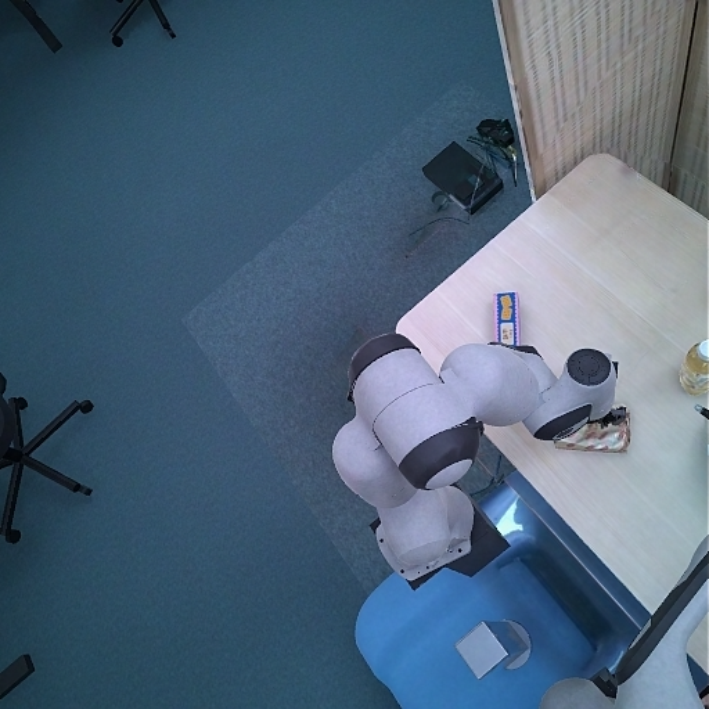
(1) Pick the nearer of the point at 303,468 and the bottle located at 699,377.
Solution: the bottle located at 699,377
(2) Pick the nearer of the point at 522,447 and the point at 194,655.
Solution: the point at 522,447
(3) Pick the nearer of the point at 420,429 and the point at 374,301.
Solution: the point at 420,429
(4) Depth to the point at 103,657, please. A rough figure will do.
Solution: 2.4 m
